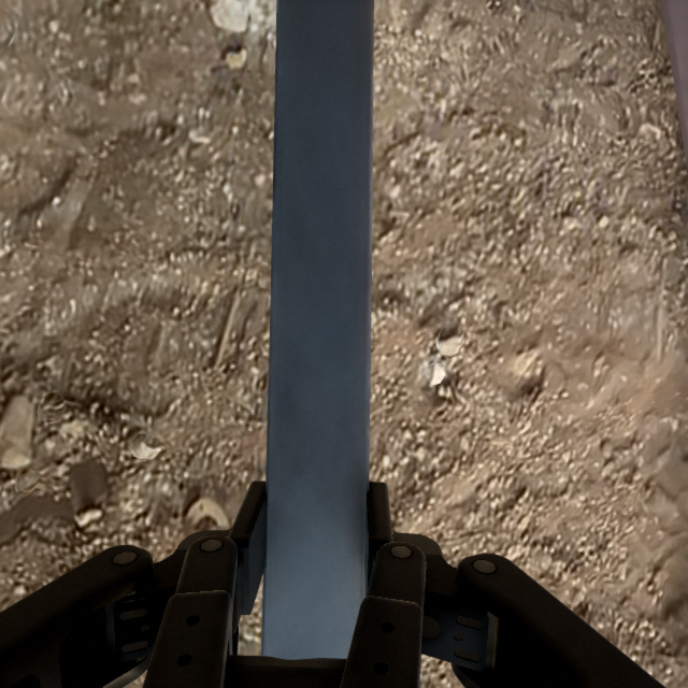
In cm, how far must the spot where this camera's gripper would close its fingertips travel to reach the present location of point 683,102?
29.0

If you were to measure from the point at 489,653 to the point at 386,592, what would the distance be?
0.092 feet

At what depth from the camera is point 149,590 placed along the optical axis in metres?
0.109

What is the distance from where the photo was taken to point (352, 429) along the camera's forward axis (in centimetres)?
15.1

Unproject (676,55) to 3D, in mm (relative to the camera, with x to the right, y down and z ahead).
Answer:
(182, -158, 269)

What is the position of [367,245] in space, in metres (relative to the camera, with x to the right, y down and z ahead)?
(0.007, -0.031, 0.155)

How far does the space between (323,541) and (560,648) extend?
77 mm

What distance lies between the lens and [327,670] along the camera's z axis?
86mm

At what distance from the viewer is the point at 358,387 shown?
0.499ft

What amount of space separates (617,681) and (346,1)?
7.47 inches

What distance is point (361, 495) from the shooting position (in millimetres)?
150

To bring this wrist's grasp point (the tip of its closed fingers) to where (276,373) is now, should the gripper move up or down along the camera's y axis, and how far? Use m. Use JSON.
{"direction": "up", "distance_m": 0.046}

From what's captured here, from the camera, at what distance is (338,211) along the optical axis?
0.510ft

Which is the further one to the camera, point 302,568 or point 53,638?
point 302,568

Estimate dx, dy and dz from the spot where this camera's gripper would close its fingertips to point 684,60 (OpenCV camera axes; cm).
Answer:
(19.4, -21.0, 10.5)

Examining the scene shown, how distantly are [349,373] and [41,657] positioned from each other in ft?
0.320

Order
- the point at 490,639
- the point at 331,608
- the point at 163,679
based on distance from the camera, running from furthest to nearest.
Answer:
the point at 331,608 → the point at 490,639 → the point at 163,679

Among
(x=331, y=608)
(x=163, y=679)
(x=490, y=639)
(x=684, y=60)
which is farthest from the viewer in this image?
(x=684, y=60)

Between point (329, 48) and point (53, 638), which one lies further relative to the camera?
point (329, 48)

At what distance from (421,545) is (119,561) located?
73 millimetres

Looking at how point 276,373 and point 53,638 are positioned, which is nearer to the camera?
point 53,638

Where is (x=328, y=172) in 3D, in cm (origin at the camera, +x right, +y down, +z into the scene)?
(-0.5, -5.5, 15.6)

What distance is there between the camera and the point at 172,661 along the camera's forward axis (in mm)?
78

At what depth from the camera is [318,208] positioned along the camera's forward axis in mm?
155

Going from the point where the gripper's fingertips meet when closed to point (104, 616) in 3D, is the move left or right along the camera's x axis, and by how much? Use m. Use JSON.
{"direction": "left", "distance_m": 0.044}

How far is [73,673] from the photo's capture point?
0.350 ft

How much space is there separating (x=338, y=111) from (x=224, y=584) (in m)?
0.138
